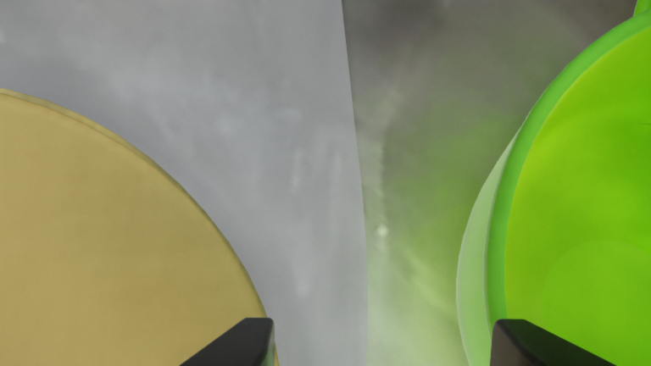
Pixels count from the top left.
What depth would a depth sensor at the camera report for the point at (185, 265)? ~164 millimetres
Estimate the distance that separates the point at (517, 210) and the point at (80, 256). ~100 millimetres
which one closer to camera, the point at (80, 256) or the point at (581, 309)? The point at (80, 256)
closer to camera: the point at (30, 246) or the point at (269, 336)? The point at (269, 336)
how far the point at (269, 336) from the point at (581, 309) ~116 millimetres
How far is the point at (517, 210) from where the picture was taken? ~185 millimetres
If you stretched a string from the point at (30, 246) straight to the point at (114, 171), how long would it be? ~23 millimetres
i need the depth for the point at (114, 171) ~166 millimetres
